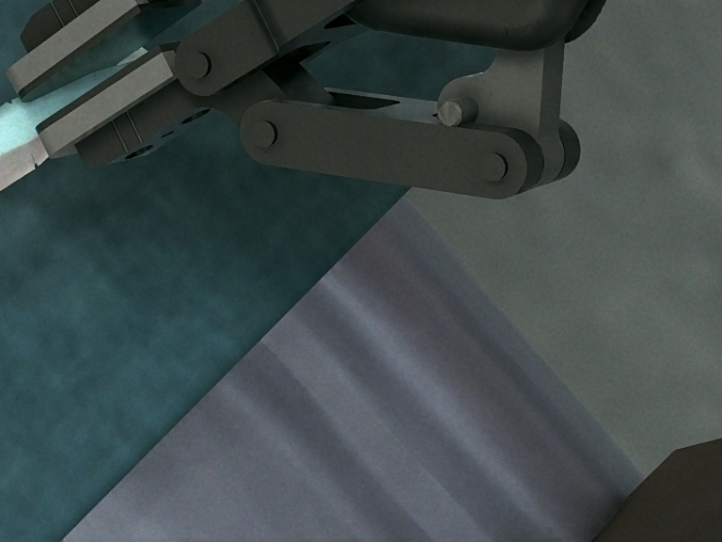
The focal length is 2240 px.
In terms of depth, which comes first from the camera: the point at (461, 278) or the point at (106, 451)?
the point at (106, 451)
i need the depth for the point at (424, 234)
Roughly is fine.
roughly 88 centimetres
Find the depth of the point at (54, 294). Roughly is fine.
roughly 49 centimetres
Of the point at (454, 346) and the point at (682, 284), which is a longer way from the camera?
the point at (682, 284)
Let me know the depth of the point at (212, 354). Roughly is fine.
roughly 49 centimetres
